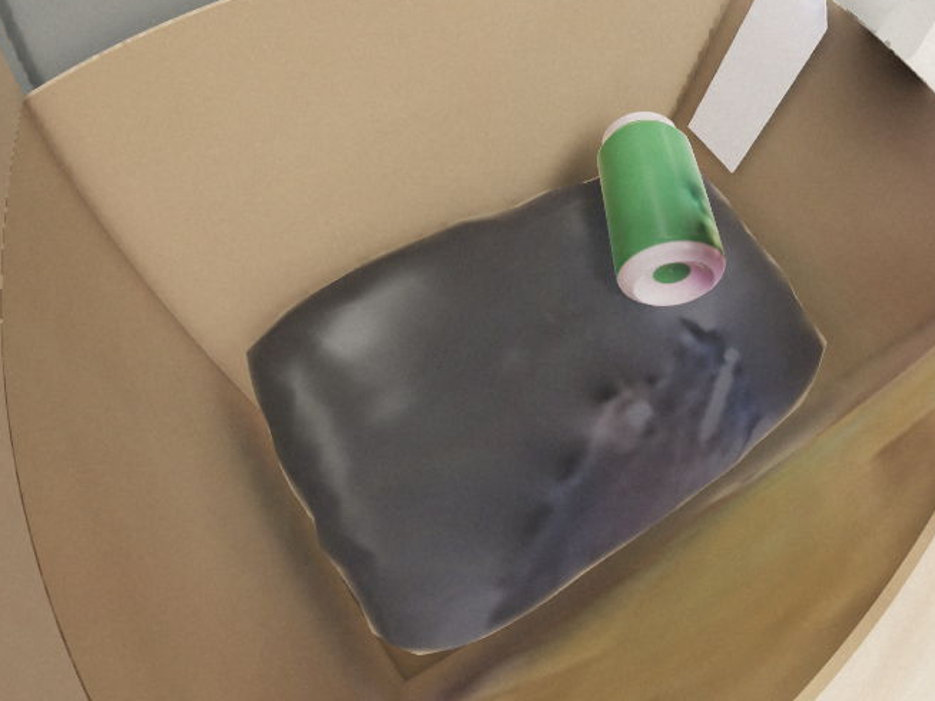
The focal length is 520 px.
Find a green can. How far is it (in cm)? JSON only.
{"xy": [677, 215], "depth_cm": 27.3}
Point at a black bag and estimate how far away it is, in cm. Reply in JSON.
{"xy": [403, 405], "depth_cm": 26.6}
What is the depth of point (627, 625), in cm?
19.9
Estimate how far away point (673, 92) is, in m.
0.39
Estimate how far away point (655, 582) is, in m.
0.24
